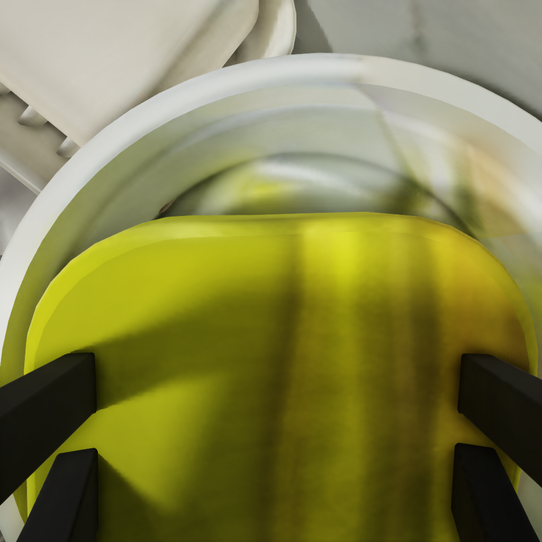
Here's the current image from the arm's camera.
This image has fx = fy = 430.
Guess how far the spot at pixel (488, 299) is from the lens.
approx. 2.7 inches
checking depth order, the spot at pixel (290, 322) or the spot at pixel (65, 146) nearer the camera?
the spot at pixel (290, 322)
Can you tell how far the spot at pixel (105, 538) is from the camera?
approx. 2.9 inches
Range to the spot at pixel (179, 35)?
approx. 3.4 inches
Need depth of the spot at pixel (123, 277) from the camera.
approx. 2.7 inches
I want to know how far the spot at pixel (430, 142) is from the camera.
approx. 3.5 inches
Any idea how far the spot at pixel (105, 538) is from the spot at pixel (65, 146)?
approx. 3.8 inches
